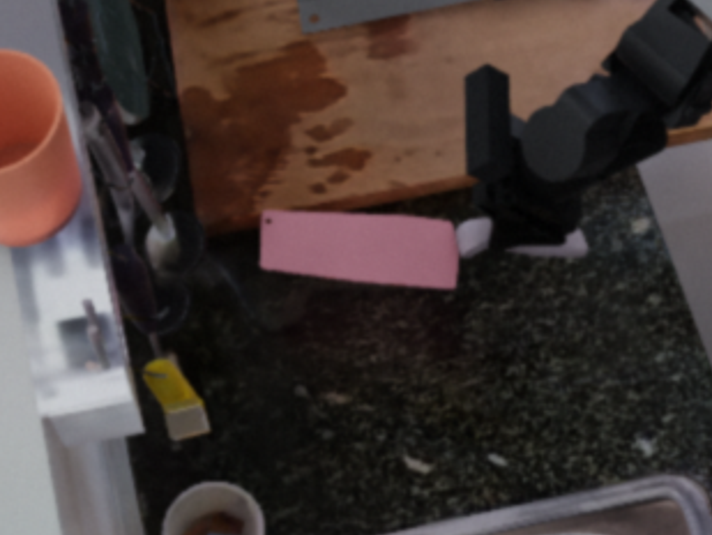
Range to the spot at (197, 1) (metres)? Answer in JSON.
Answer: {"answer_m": 1.76}
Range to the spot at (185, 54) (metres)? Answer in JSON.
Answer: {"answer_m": 1.73}
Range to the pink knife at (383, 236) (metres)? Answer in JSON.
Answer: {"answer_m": 1.58}
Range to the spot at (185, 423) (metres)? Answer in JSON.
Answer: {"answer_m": 1.21}
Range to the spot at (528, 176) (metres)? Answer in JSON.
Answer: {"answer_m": 1.46}
